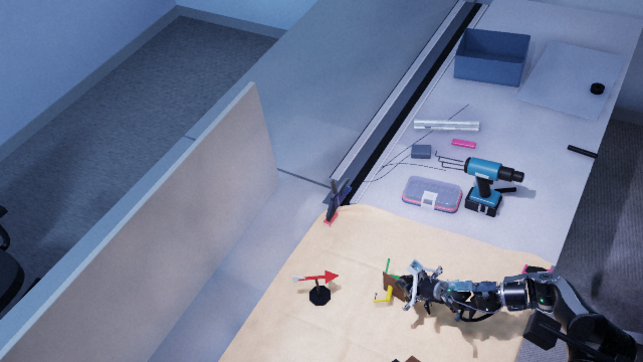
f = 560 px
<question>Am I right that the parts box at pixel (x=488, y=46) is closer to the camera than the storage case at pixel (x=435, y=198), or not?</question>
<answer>No.</answer>
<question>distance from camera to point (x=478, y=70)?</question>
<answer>In this image, the depth of point (x=478, y=70) is roughly 221 cm.</answer>
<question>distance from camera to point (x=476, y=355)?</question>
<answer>The camera is separated from point (x=476, y=355) by 149 cm.</answer>
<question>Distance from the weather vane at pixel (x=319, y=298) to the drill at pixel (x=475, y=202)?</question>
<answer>The segment joining the drill at pixel (x=475, y=202) and the weather vane at pixel (x=319, y=298) has a length of 58 cm.</answer>
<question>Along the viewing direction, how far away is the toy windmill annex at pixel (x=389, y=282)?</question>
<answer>The depth of the toy windmill annex at pixel (x=389, y=282) is 161 cm.</answer>
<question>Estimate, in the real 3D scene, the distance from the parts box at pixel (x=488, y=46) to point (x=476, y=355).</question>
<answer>The vector from the parts box at pixel (x=488, y=46) to point (x=476, y=355) has a length of 136 cm.</answer>
